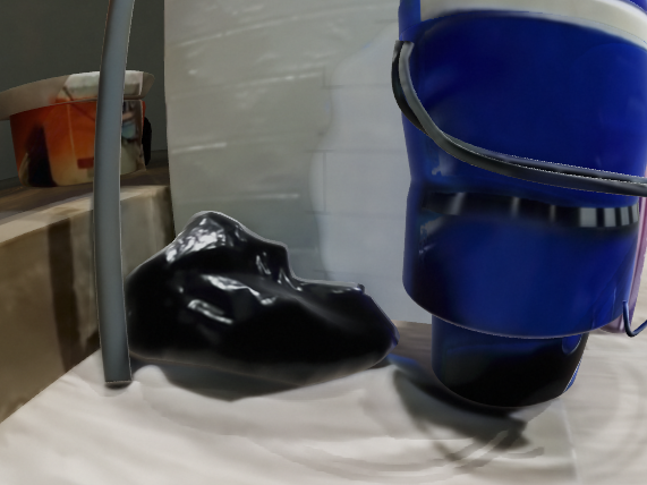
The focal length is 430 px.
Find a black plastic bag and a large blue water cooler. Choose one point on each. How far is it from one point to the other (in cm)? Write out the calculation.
Black plastic bag: pixel (221, 309), depth ≈ 38.3 cm
Large blue water cooler: pixel (564, 134), depth ≈ 24.8 cm
Offset across the image ≈ 28.5 cm
Depth offset = 38.3 - 24.8 = 13.5 cm
Straight-line distance = √(offset across the image² + depth offset²) = √(28.5² + 13.5²) = 31.5 cm
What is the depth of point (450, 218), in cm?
31.0
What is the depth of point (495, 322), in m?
0.304
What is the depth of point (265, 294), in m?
0.392
